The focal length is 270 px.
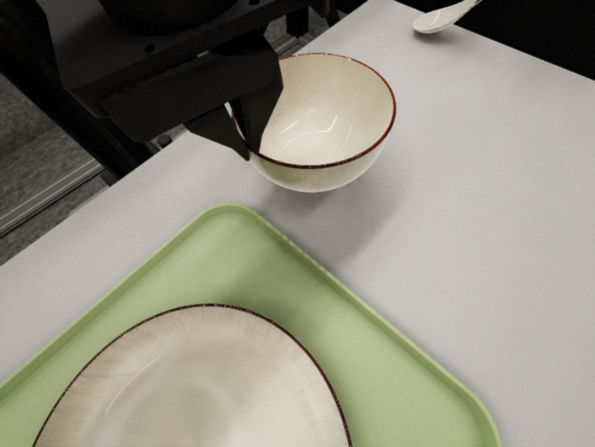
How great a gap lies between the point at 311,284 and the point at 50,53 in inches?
21.04

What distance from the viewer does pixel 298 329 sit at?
19.8 centimetres

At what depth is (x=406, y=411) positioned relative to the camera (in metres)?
0.17

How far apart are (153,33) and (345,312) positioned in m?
0.19

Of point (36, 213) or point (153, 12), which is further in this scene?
point (36, 213)

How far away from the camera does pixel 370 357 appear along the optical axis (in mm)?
188

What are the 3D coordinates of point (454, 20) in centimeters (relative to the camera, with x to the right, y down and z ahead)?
(18.9, -24.3, 31.9)

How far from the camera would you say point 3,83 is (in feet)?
4.19

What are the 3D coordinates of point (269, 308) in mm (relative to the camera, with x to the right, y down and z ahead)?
(-22, 65, 205)

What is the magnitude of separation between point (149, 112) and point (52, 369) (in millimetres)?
208

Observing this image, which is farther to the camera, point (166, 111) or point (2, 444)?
point (2, 444)

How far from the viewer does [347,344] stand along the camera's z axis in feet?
0.63

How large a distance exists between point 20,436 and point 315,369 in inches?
7.87

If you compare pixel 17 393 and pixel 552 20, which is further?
pixel 552 20

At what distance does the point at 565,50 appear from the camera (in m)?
0.94

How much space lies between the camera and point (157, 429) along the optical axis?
0.539 feet

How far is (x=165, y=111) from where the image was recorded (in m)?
0.11
